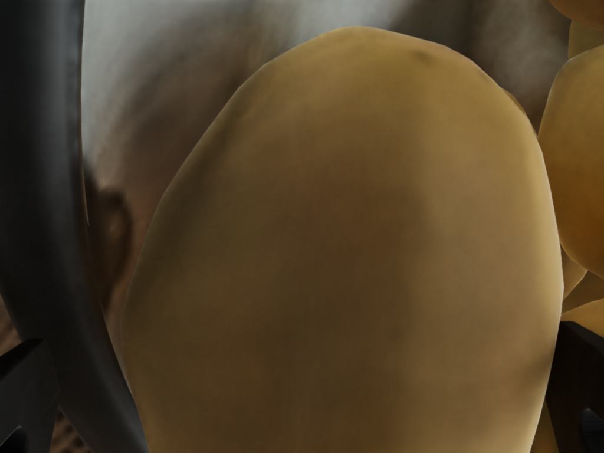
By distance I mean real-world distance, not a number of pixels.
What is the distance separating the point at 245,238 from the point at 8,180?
0.125 ft

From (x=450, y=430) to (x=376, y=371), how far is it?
0.013m

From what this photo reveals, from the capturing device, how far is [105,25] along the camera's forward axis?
0.096 meters

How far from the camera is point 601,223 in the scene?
0.440 feet

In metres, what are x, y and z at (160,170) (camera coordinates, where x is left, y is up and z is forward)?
(0.026, 0.010, 0.123)

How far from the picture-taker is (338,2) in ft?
0.451

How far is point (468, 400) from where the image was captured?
3.50 inches

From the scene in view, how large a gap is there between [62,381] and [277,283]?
0.065 m

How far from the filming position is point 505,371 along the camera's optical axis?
0.091 m

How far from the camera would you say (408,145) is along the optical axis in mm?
89

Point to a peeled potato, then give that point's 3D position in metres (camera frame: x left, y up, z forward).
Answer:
(315, 325), at (-0.002, -0.013, 0.088)

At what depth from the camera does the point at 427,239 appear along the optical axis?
8.7 centimetres

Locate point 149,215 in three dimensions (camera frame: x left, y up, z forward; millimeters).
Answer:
(29, 2, 127)

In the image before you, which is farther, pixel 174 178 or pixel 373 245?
pixel 174 178

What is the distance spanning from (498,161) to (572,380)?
0.130ft

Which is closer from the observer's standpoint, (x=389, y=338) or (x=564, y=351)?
(x=389, y=338)

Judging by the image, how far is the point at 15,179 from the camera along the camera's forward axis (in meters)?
0.099
